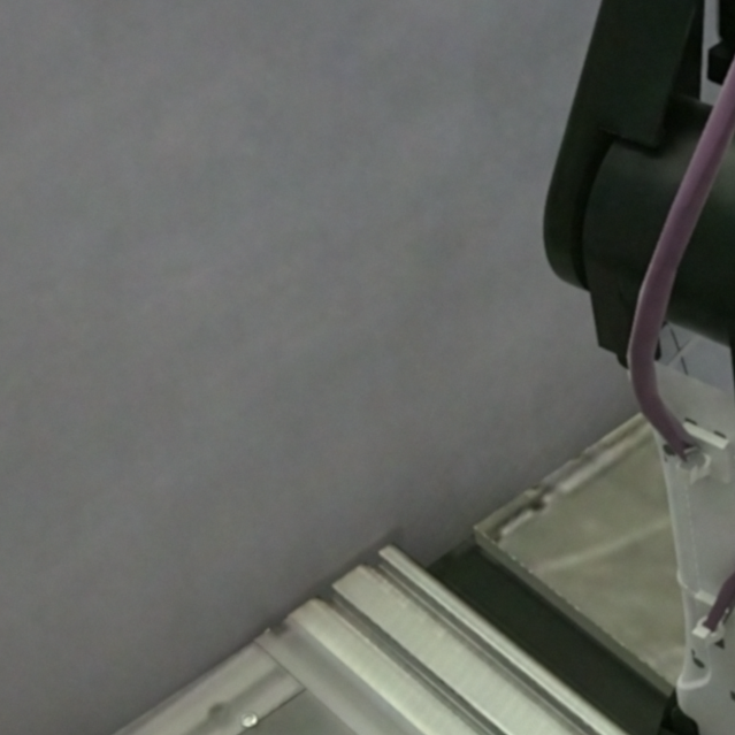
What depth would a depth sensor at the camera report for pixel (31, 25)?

It's 29.4 inches away.

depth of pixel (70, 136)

Approximately 30.9 inches.

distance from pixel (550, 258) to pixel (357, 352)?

Around 14.0 inches, point to point.

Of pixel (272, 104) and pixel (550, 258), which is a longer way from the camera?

Pixel (272, 104) is farther.

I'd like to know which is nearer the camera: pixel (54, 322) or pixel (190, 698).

Pixel (54, 322) is nearer.

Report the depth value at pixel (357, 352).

Around 37.7 inches.

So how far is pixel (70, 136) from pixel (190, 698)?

approx 12.6 inches

